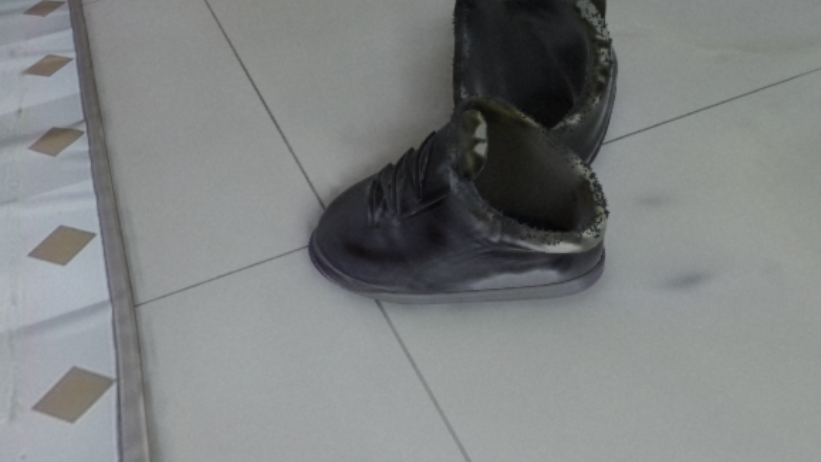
the black shoe at pixel (x=531, y=212) real width	198mm.
the black shoe at pixel (x=531, y=212) camera distance	580mm.
